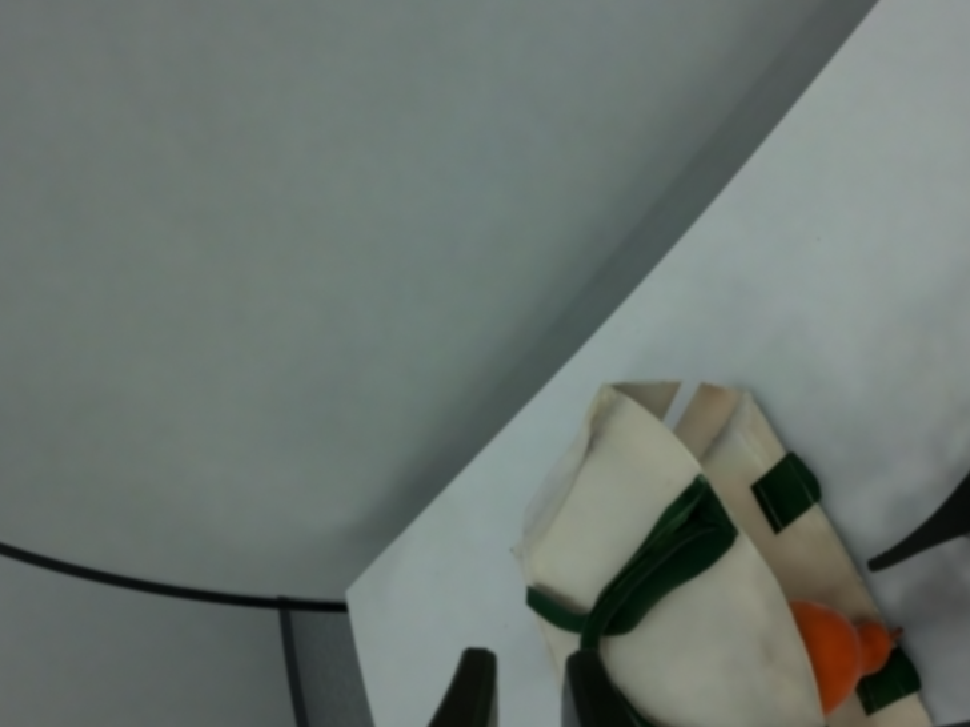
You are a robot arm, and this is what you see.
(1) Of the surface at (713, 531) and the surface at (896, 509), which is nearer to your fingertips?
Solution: the surface at (713, 531)
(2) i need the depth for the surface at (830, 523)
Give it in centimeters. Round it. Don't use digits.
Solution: twenty-six centimetres
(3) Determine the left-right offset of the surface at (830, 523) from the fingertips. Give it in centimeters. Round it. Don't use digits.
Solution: right: twenty centimetres
